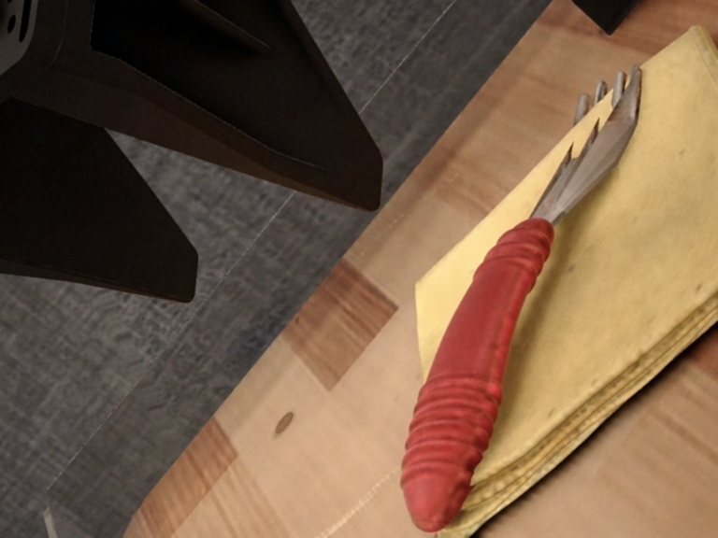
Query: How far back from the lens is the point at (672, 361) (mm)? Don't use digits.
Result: Four hundred eleven millimetres.
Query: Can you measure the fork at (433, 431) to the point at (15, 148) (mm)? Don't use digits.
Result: One hundred eleven millimetres.
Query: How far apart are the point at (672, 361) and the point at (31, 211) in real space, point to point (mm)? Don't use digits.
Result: One hundred forty-three millimetres.
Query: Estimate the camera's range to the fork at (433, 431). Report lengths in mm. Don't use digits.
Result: Four hundred thirty-four millimetres.
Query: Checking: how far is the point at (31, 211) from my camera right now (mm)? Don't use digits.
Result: Four hundred forty-two millimetres.
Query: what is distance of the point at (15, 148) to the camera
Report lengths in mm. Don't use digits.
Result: Four hundred forty-four millimetres.
